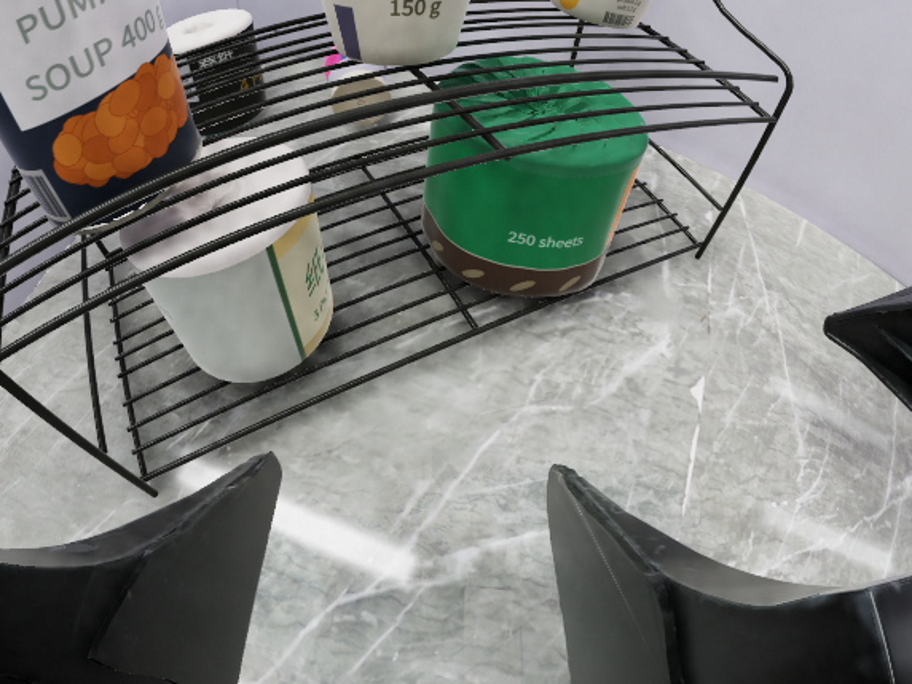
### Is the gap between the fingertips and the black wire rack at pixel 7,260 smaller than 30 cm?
Yes

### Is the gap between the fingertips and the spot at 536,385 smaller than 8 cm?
No

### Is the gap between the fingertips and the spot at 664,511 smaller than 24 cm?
Yes

